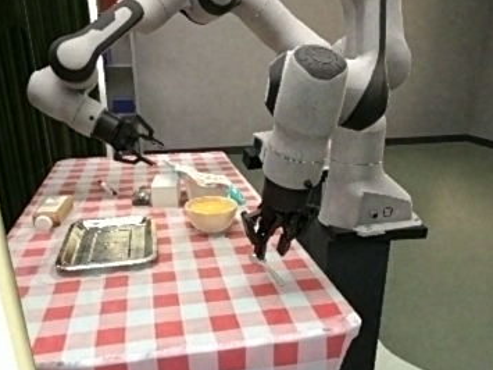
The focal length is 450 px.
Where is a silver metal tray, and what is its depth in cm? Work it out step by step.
Position in the image: (124, 248)
Opposite edges: (61, 246), (156, 237)
Span in the image = √((156 − 61)² + (246 − 237)²) = 95 px
Physical span ≈ 18.4 cm
Depth = focal length × physical span / span in the image = 450 × 18.4 / 95 = 87.2 cm
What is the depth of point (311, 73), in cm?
54.6
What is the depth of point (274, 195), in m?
0.665
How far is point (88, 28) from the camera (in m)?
1.015
